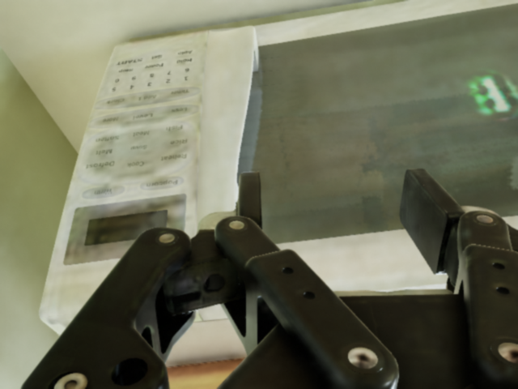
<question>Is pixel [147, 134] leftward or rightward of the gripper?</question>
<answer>left</answer>
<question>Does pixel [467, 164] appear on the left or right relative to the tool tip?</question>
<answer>right</answer>
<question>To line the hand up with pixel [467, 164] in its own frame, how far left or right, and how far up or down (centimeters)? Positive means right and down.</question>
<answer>10.5, 3.1</answer>
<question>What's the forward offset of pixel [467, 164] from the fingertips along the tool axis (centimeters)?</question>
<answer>10.0</answer>
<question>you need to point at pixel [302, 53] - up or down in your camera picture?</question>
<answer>up</answer>
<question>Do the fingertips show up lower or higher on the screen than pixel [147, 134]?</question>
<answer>lower</answer>
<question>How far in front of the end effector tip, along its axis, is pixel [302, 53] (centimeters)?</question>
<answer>23.7</answer>
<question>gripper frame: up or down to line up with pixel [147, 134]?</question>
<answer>down</answer>
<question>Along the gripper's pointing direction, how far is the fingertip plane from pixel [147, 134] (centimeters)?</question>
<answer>16.5</answer>
